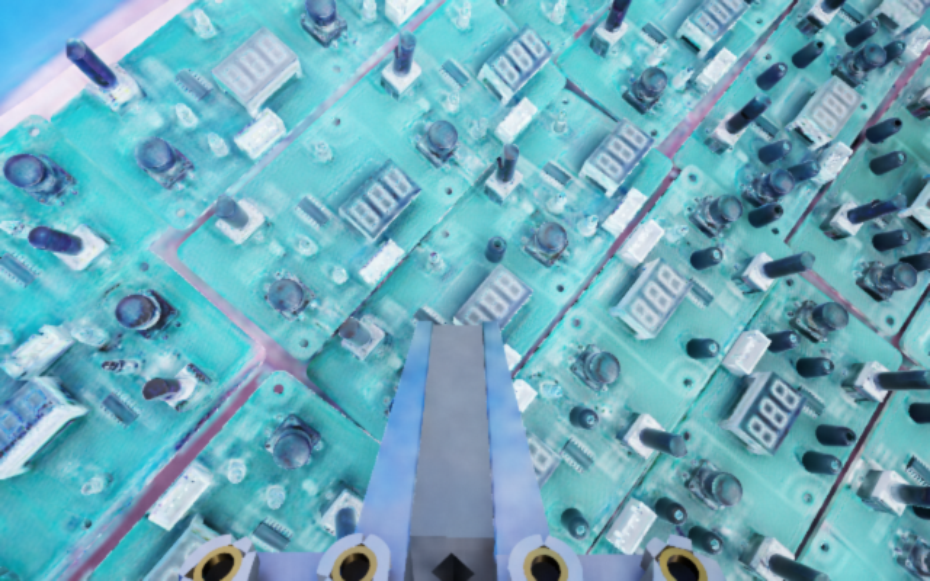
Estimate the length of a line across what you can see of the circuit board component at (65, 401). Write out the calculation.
True size ~ 5.2 cm
Opposite edges: (13, 352), (150, 481)
Size in pixels = sqrt((150 - 13)**2 + (481 - 352)**2) = 188 px
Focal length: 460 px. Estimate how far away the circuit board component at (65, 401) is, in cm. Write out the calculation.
Depth = focal length * true size / size in pixels = 460 * 5.2 / 188 = 12.7 cm
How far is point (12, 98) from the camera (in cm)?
13.9
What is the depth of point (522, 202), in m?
0.163
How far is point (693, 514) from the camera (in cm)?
14.7
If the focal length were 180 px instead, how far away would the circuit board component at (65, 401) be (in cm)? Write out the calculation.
Depth = focal length * true size / size in pixels = 180 * 5.2 / 188 = 5.0 cm
